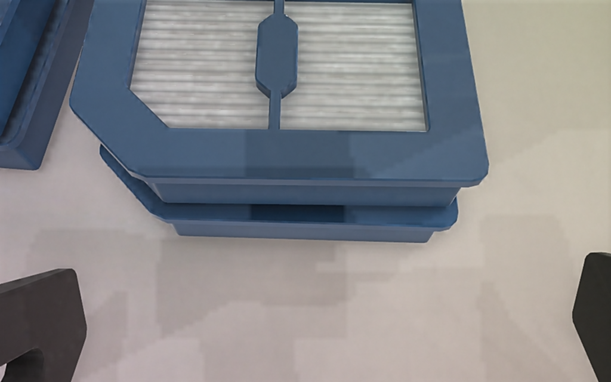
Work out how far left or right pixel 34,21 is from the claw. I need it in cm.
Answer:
Left: 7.5 cm
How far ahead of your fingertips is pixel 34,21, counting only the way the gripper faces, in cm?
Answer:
6.3 cm
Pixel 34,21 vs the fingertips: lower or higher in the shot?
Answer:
Higher
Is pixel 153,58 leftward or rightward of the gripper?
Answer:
Left
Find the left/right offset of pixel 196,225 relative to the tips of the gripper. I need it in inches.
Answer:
Left: 1.2 in
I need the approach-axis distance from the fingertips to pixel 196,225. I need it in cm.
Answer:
3.7 cm
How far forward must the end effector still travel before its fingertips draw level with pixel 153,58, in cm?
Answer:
4.2 cm
